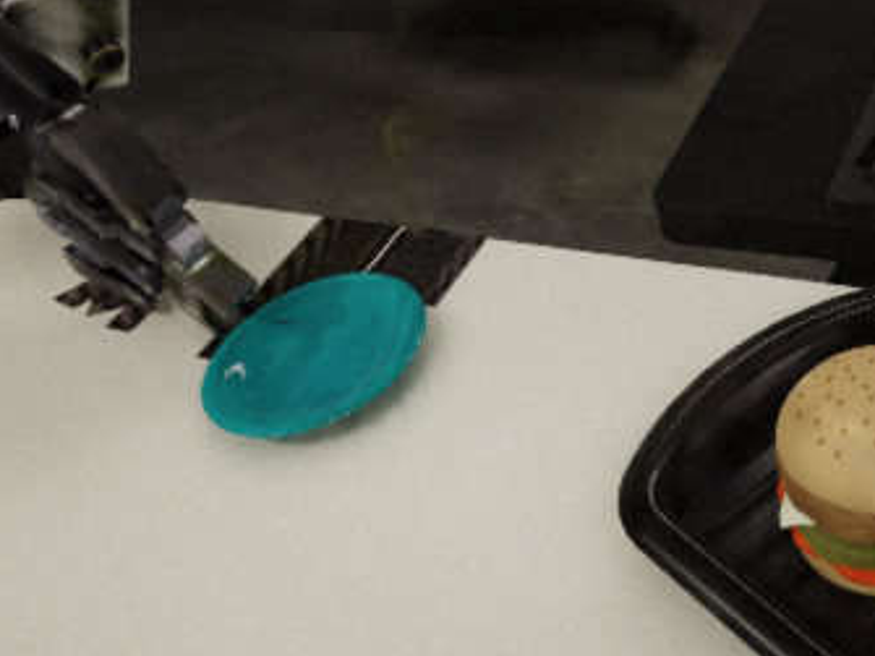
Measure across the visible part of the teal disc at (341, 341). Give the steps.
Real size: about 10.6 cm
Edge pixels: (205, 410), (422, 301)
Size in pixels = sqrt((422 - 205)^2 + (410 - 301)^2) = 243 px
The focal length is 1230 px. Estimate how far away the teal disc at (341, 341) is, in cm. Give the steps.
Distance = focal length * real size / size in pixels = 1230 * 10.6 / 243 = 53.7 cm
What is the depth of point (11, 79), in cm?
55.0
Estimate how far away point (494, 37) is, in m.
2.358
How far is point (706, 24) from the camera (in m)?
2.228
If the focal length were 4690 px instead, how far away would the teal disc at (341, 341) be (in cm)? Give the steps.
Distance = focal length * real size / size in pixels = 4690 * 10.6 / 243 = 204.6 cm
